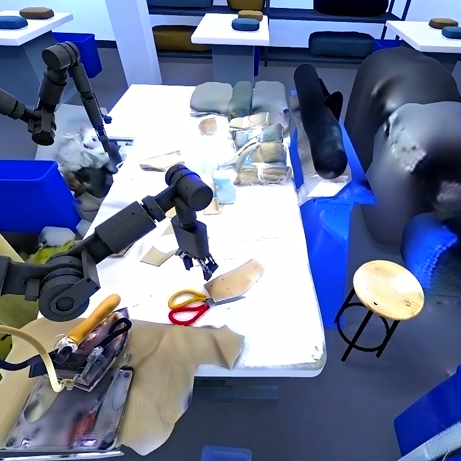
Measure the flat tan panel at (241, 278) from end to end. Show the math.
True size ≈ 18.9 cm
Edges: (210, 295), (263, 267)
Apparent size = √((263 − 210)² + (295 − 267)²) = 60 px
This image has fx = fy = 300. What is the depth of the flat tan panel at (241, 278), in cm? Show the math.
Depth = focal length × true size ÷ apparent size = 300 × 18.9 ÷ 60 = 94.5 cm
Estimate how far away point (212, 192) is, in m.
0.604
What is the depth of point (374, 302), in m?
1.192
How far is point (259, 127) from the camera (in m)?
1.415
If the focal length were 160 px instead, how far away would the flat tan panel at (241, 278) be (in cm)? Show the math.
Depth = focal length × true size ÷ apparent size = 160 × 18.9 ÷ 60 = 50.4 cm
